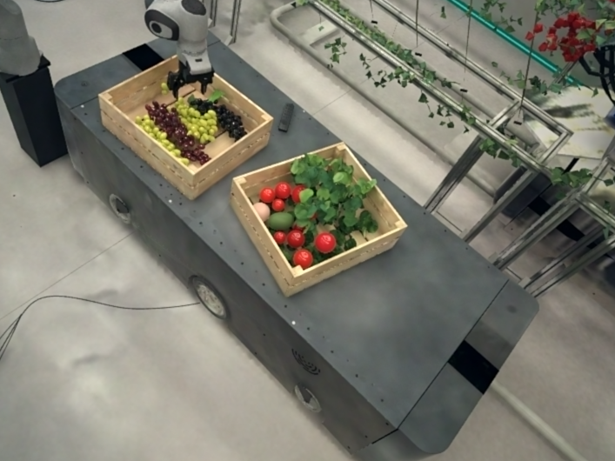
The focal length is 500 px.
viewer distance to point <95, 416> - 1.68 m.
point <518, 368> behind point <170, 30> (depth) - 0.72 m.
point <196, 103> depth (from camera) - 1.80 m.
point <232, 229> depth - 1.63 m.
true distance point <59, 150> to point <556, 234> - 2.25 m.
point <232, 229> ↔ point <518, 368> distance - 1.37 m.
point <556, 234> camera range - 2.35 m.
